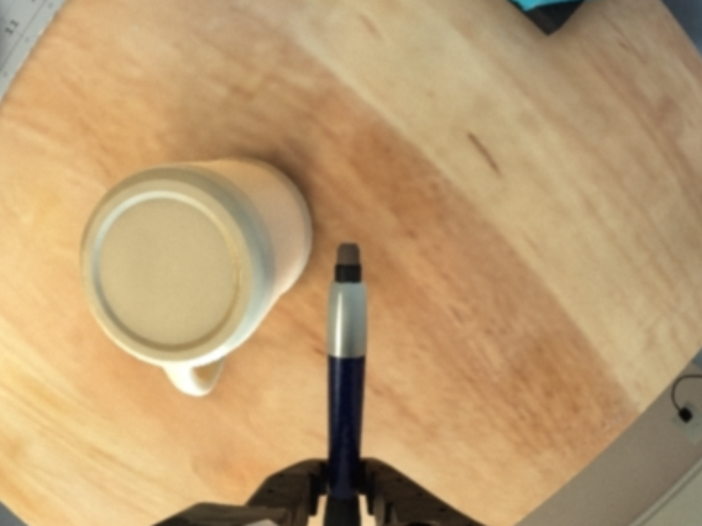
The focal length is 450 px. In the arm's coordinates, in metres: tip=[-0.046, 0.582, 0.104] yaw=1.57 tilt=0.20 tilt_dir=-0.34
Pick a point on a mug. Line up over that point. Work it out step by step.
Mug: at (211, 254)
Going straight down, the gripper lands at: (327, 339)
Gap right in the picture: about -0.031 m
Gap up in the picture: about 0.063 m
Picture right, in the arm's axes = (cos(yaw), sin(yaw)) = (cos(1.57), sin(1.57)) = (0.001, 1.000)
Picture up, in the arm's axes = (-sin(yaw), cos(yaw)) = (-1.000, 0.001)
Move = gap right * picture right + gap up * picture up = -0.031 * (0.001, 1.000) + 0.063 * (-1.000, 0.001) = (-0.063, -0.031) m
New position = tip + move = (-0.046, 0.582) + (-0.063, -0.031) = (-0.109, 0.551) m
Distance to move = sqrt((-0.063)^2 + (-0.031)^2) = 0.070 m
Lined up already (within 0.02 m)? 0.070 >= 0.02, so no
